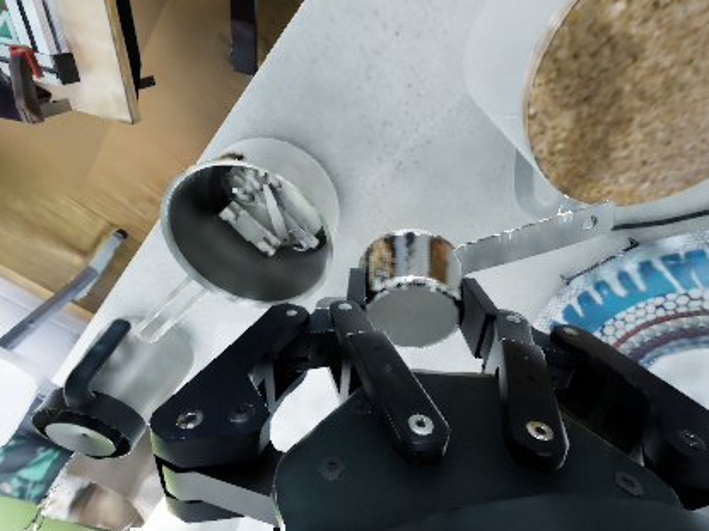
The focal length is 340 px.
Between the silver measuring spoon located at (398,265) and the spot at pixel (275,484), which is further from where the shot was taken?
The silver measuring spoon located at (398,265)

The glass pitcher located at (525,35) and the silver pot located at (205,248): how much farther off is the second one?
9.2 inches

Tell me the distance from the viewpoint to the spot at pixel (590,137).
6.3 inches

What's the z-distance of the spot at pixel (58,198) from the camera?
61.5 inches

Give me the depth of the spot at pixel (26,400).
44.9 inches

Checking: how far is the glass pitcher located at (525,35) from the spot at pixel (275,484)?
8.6 inches

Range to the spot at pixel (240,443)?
2.7 inches

